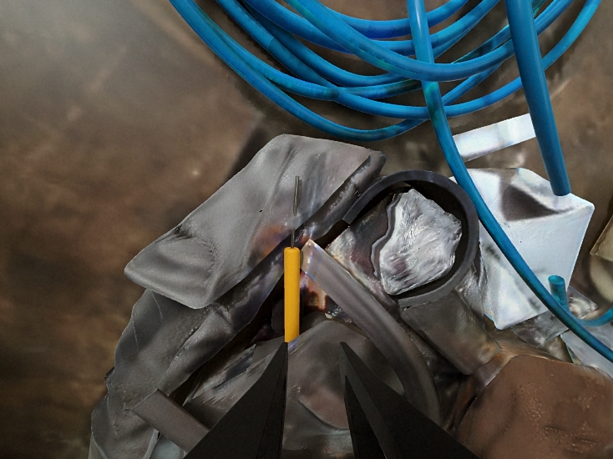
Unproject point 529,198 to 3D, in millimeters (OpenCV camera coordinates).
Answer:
(201, -29, 181)

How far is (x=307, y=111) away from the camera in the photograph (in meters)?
0.145

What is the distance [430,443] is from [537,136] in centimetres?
19.9

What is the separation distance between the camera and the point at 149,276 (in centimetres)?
12.6

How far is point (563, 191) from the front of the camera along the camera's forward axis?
0.543 ft

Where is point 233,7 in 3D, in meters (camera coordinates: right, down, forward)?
(-0.050, -0.150, 0.126)

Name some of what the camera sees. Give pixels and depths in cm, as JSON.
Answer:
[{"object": "yellow handled awl", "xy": [293, 310], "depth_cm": 14.6}, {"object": "blue hose", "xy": [326, 67], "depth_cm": 14.5}, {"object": "whitish jagged chunk", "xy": [443, 236], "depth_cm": 16.4}]

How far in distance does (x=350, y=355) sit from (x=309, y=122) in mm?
155

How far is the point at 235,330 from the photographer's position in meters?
0.144

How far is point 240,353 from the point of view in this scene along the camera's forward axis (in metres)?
0.179

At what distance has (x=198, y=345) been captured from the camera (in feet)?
0.456

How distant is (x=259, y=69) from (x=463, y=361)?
13.45 inches

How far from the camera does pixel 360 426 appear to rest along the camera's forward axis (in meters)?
0.083

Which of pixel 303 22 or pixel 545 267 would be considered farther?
pixel 545 267

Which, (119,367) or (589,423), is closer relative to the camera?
(119,367)

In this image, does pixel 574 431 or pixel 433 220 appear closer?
pixel 433 220

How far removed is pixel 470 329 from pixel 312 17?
0.298m

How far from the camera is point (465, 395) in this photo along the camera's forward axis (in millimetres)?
227
